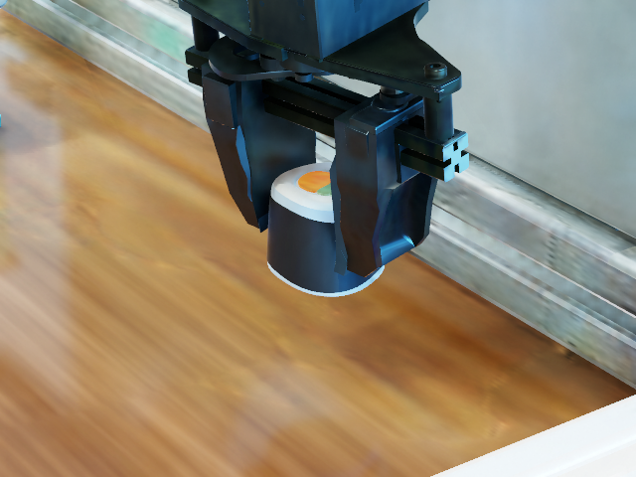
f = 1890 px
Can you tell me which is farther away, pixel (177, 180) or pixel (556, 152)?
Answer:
Pixel (177, 180) is deeper.
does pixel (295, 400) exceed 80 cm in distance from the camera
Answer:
No
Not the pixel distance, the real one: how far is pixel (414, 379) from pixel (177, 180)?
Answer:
Looks like 16.3 cm.
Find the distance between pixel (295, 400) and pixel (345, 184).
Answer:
approx 7.1 cm
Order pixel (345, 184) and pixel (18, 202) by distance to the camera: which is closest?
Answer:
It's pixel (345, 184).
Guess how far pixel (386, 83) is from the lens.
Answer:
Pixel (386, 83) sits about 49.6 cm away.
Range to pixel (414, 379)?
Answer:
The depth is 56.1 cm.
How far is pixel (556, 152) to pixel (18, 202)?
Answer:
About 20.2 cm, straight-line.
